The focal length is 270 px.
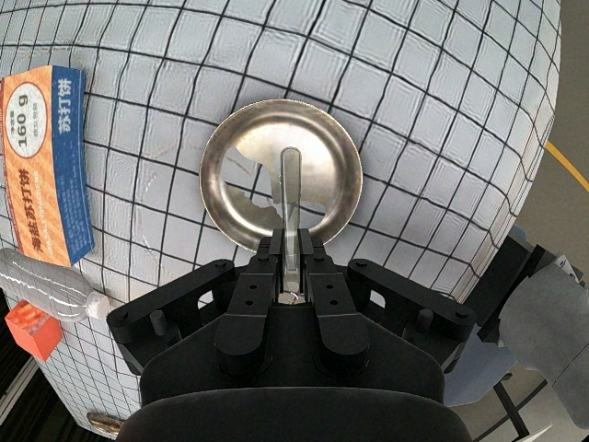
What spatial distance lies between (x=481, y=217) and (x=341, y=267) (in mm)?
235

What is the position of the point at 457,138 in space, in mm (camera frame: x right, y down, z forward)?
(158, -79, 222)

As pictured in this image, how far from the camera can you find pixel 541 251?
0.268 meters

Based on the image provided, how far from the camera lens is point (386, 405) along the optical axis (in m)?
0.028

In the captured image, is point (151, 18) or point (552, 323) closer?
point (151, 18)

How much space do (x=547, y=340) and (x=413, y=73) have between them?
35.8 cm

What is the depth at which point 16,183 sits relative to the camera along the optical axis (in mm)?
173

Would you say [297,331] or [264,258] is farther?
[264,258]

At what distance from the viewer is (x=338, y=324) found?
0.066m

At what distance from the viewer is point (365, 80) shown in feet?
0.664

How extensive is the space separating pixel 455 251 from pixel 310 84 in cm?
23.6

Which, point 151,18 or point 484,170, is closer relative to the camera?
point 151,18

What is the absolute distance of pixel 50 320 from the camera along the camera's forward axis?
0.943 ft

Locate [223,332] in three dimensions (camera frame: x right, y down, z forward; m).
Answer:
(-0.018, 0.028, 0.063)

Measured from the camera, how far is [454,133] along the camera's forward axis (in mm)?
220

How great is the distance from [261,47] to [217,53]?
37 mm

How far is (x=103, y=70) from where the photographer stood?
183 mm
